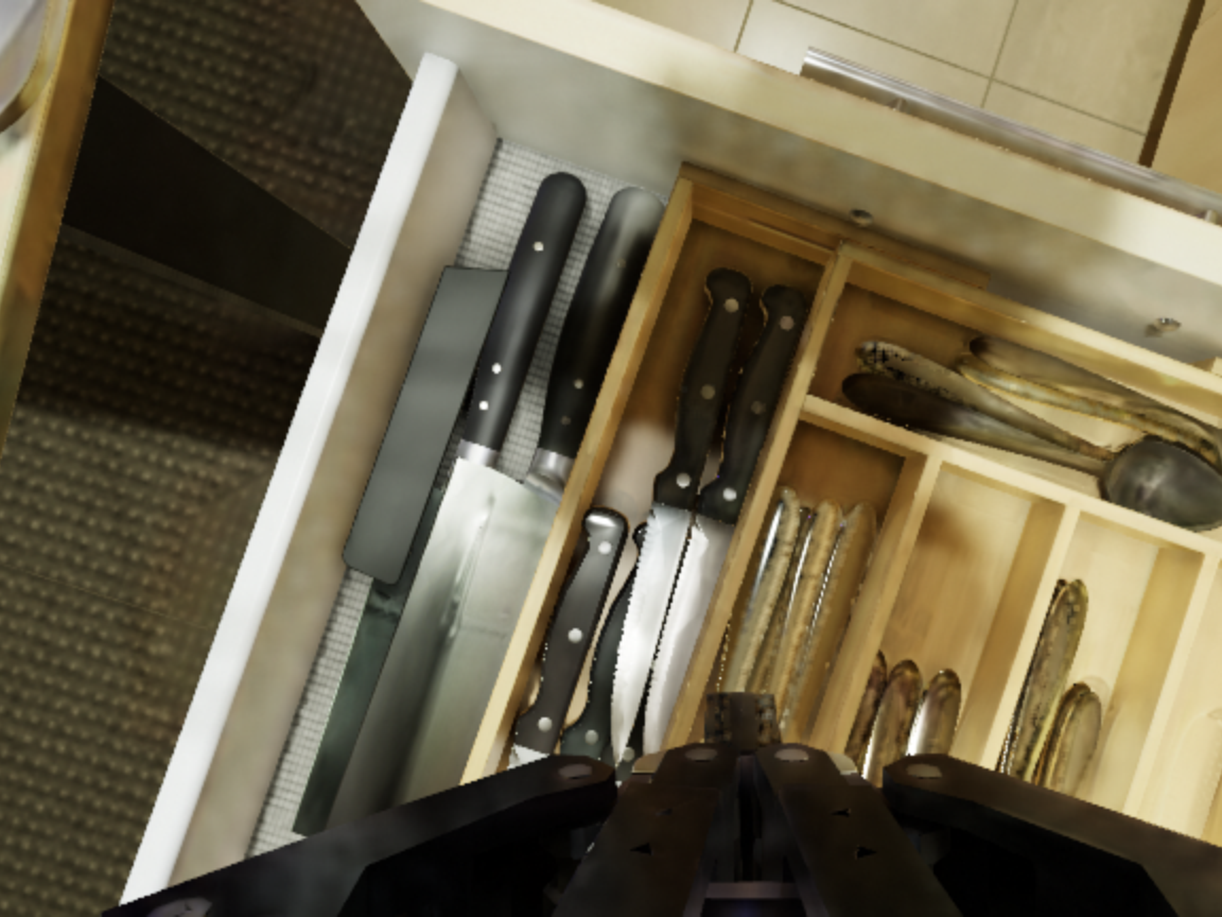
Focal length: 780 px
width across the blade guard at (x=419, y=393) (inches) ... 1.0
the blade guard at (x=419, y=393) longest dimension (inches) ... 5.5
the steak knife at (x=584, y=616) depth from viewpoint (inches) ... 13.0
